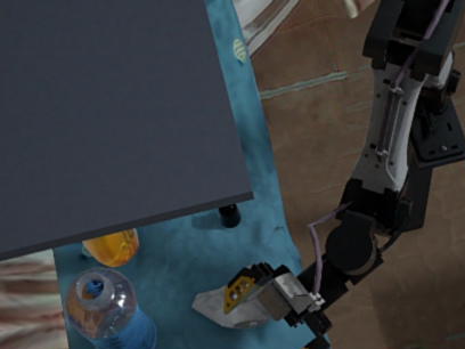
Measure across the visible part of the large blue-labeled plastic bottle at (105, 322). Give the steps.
True size ≈ 8.0 cm
Endpoints: (87, 339), (136, 296)
Apparent size = √((136 - 87)² + (339 - 296)²) = 65 px
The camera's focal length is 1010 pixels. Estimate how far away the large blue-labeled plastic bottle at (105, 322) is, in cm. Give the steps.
Depth = focal length · true size / apparent size = 1010 · 8.0 / 65 = 124.3 cm
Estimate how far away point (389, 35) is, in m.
1.137
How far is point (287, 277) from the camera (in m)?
1.231
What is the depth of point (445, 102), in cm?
152.6
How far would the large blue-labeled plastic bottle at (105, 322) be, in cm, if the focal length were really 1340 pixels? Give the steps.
Depth = focal length · true size / apparent size = 1340 · 8.0 / 65 = 164.9 cm
